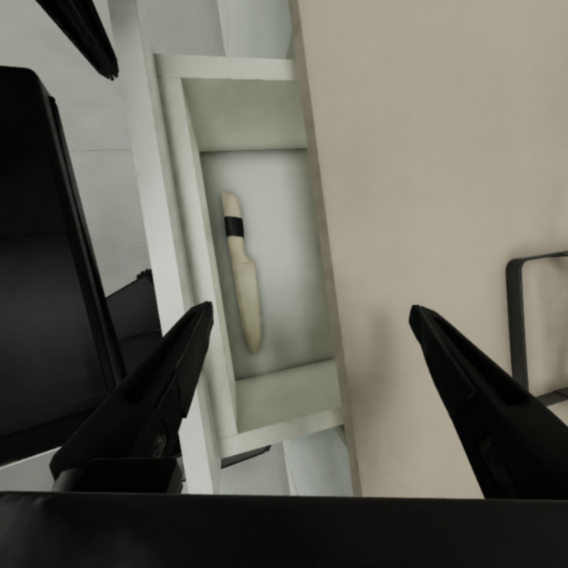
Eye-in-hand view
How far is the white knife from the end of the gripper fingers? Measure in centimeters. Just the number.

23.4

How far is the dark gray rack at pixel (515, 267) from the end of the gripper fingers? Measure in centimeters. Just the number.

17.9

How far is point (260, 295) from the end of the gripper fingers? Measure in centimeters. Just the number.

24.0

How far is point (89, 312) from the end of the gripper fingers? Measure in centimeters. Just the number.

15.8

How far is point (227, 157) from the end of the gripper fingers? Measure in centimeters. Just the number.

29.7

